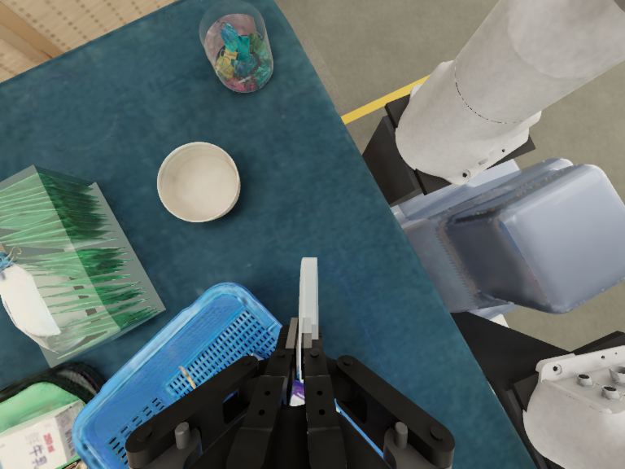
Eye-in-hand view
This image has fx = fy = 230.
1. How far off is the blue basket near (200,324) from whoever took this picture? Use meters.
about 0.31 m
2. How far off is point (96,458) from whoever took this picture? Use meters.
about 0.27 m
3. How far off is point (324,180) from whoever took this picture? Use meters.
about 0.40 m
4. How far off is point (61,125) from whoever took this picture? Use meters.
about 0.40 m
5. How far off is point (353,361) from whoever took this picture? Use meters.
about 0.13 m
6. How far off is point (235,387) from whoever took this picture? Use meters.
about 0.12 m
